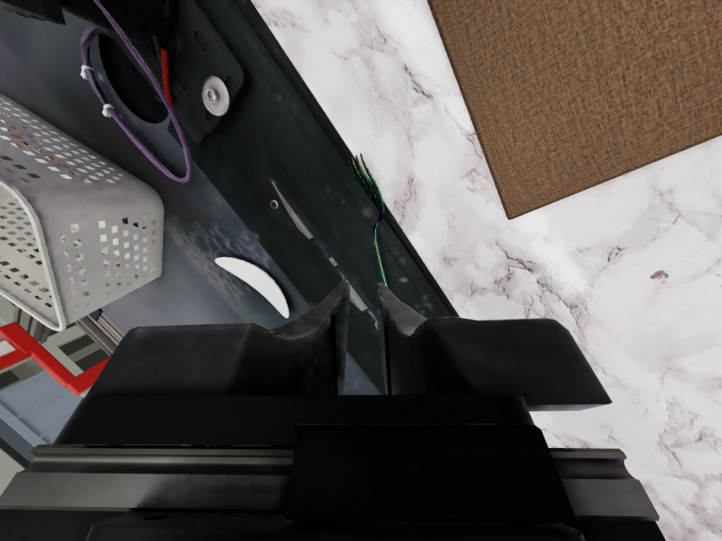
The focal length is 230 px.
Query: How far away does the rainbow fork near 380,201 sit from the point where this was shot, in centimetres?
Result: Close to 20.3cm.
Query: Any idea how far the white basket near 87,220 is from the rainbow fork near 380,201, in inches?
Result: That's roughly 11.0in.
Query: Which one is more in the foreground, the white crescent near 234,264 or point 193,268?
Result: That would be the white crescent near 234,264.
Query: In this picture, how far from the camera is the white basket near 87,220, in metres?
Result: I'd estimate 0.218m.
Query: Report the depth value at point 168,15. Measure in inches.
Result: The depth is 7.1in.
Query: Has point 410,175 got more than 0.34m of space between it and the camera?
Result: no
